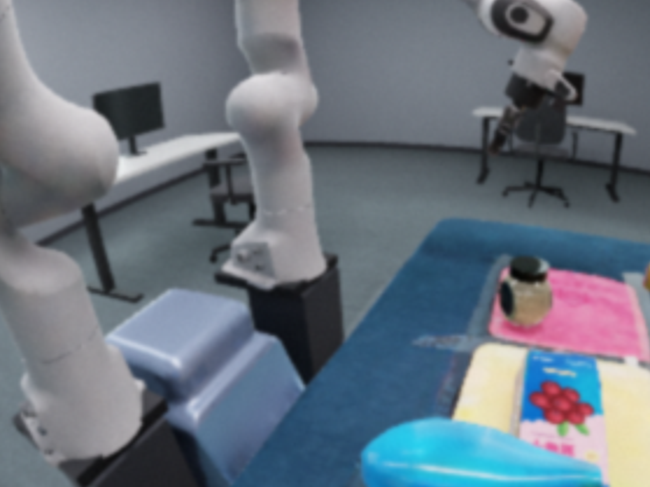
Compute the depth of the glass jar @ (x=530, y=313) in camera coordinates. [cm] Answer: 62.8 cm
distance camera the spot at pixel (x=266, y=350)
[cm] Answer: 78.0 cm
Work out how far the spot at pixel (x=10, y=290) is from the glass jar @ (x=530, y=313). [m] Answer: 0.689 m
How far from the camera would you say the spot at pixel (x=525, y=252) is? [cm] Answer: 94.2 cm
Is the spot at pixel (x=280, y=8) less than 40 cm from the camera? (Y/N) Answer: N
